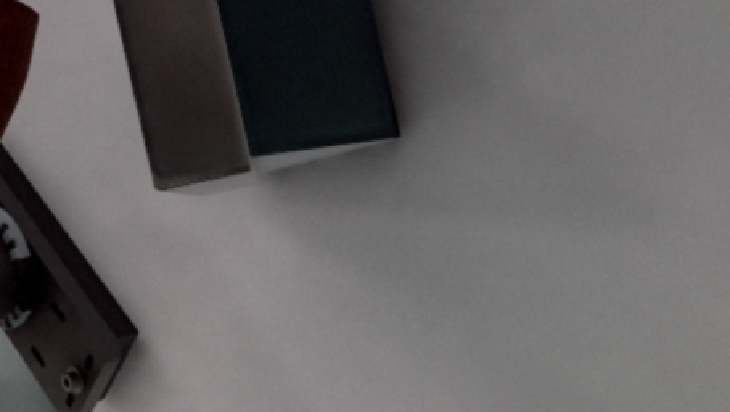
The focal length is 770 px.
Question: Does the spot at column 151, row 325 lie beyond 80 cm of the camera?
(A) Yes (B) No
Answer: (B) No

